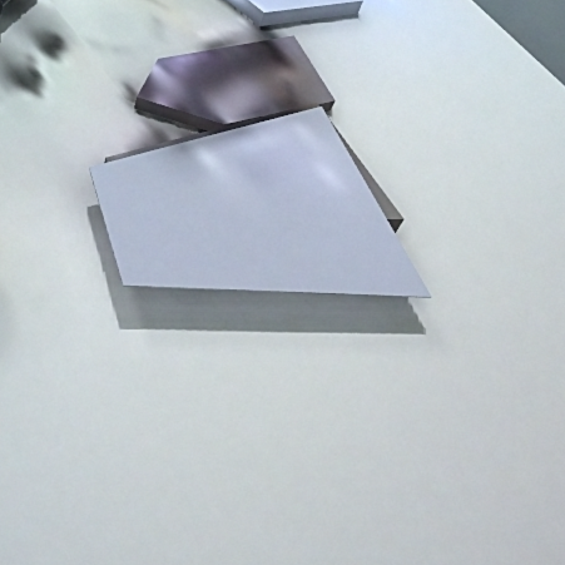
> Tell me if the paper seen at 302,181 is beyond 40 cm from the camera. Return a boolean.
true
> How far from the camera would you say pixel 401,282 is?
44.7 cm
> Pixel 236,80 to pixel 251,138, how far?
7.0 cm
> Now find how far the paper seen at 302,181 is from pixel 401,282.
8.6 cm
